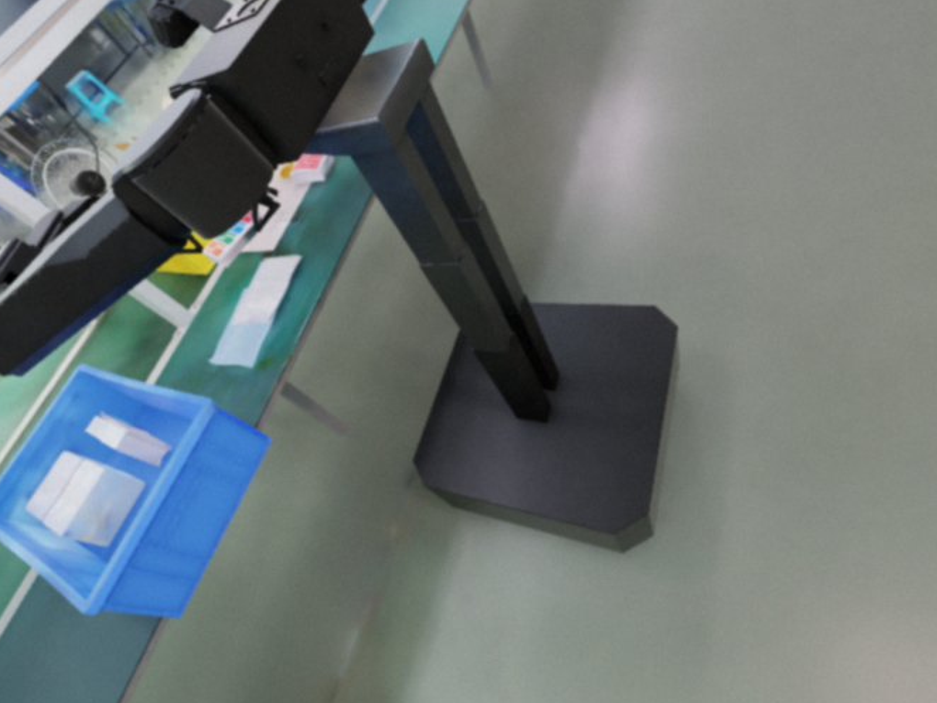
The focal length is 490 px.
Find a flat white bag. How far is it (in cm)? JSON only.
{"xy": [261, 304], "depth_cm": 113.9}
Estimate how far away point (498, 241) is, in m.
0.892
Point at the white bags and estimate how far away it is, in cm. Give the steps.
Pixel: (105, 492)
Edge pixels: (65, 486), (123, 521)
Span in pixels = sqrt((123 - 65)^2 + (521 - 486)^2) = 68 px
True span: about 12.7 cm
Distance = focal length * true span / span in pixels = 490 * 12.7 / 68 = 91.5 cm
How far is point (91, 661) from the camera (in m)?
0.849
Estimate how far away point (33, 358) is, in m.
0.645
